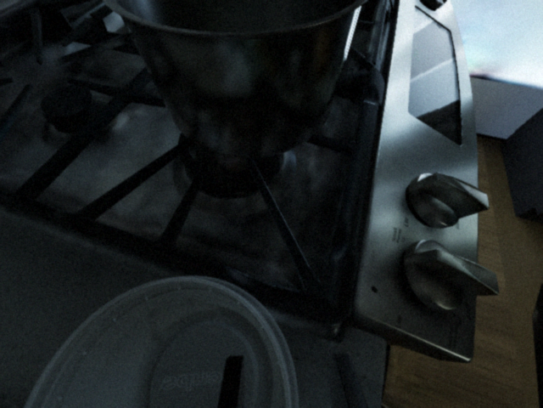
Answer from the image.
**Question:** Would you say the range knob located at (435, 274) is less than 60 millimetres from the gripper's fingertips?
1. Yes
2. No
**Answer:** 2

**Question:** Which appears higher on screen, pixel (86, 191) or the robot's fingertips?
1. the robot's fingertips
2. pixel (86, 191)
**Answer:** 2

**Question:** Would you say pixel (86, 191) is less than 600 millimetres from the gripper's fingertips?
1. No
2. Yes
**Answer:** 2

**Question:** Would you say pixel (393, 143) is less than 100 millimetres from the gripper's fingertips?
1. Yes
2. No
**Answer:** 2

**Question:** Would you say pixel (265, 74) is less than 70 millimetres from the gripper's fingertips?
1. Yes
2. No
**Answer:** 2

